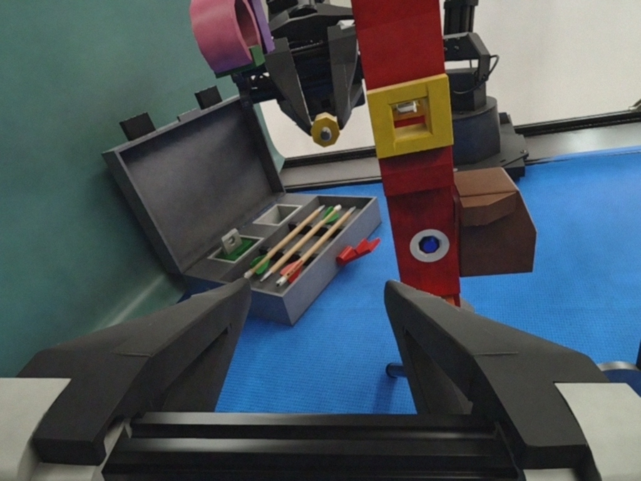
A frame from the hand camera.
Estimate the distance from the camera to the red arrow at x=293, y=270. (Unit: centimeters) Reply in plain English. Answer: The camera is 48.6 centimeters from the red arrow at x=293, y=270.
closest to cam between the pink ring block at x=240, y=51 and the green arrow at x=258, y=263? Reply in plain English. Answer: the pink ring block
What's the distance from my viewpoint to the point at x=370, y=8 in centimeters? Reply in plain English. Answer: It's roughly 14.5 centimeters from the lens.
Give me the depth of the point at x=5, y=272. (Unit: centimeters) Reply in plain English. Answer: It's about 39.6 centimeters away.
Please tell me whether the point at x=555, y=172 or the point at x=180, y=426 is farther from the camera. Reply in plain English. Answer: The point at x=555, y=172.
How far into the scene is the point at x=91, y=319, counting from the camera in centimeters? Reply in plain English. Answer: Maybe 47.1 centimeters.
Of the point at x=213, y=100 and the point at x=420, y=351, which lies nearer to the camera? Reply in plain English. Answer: The point at x=420, y=351 is nearer.
